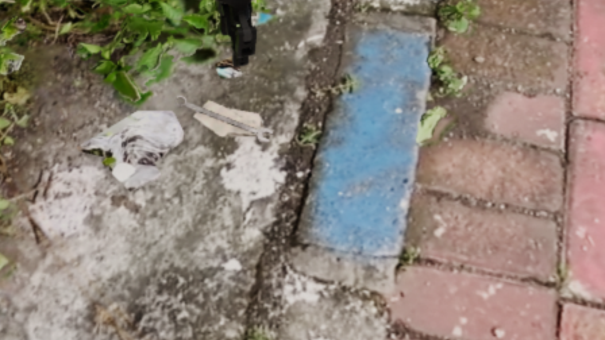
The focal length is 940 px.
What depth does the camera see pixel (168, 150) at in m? 1.29 meters
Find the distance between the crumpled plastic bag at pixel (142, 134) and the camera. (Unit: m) 1.28 meters
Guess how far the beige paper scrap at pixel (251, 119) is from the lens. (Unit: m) 1.33 meters
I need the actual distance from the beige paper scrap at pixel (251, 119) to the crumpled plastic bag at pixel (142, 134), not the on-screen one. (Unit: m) 0.16 meters
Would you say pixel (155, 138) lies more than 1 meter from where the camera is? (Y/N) Y
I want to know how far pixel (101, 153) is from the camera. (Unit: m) 1.28 meters
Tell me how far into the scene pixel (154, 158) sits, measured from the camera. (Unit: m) 1.28 meters
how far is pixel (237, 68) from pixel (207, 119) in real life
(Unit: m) 0.10 meters
